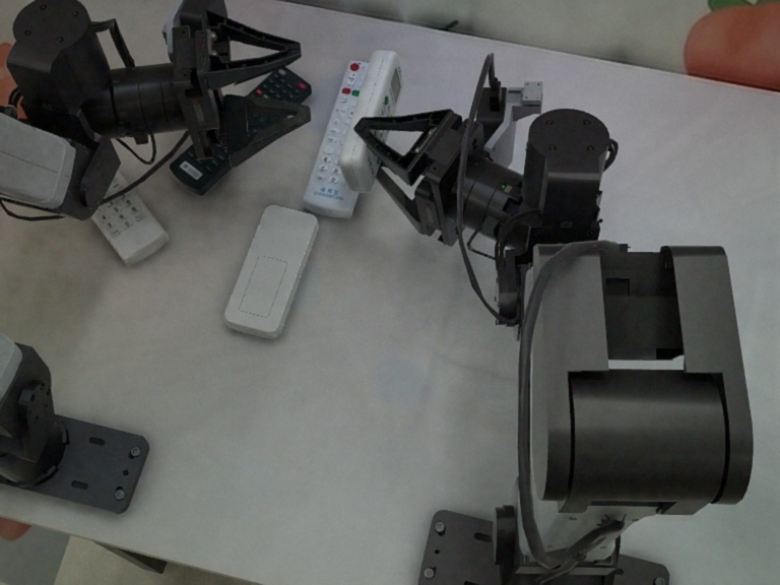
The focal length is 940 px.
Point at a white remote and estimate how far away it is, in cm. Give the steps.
Position in the image: (389, 83)
Edges: (350, 189), (393, 51)
Apparent size = sqrt((393 - 350)^2 + (189 - 51)^2) = 145 px
Physical size: about 12.8 cm
Distance from the camera = focal length * physical size / apparent size = 940 * 12.8 / 145 = 83.0 cm
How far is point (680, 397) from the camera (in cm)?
42.3
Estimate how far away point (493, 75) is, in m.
0.753
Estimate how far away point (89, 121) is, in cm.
76.9
